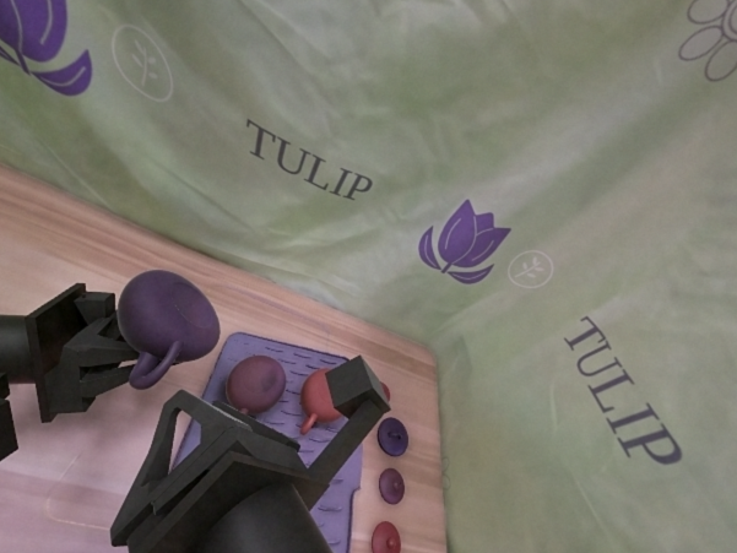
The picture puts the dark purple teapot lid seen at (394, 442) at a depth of 46.5 centimeters.
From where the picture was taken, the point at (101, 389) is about 24.4 centimeters away.
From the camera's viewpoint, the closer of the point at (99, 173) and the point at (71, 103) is the point at (71, 103).
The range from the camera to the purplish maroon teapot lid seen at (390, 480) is 42.5 centimeters.
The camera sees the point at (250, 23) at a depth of 27.5 centimeters.
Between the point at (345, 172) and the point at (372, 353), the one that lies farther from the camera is the point at (372, 353).
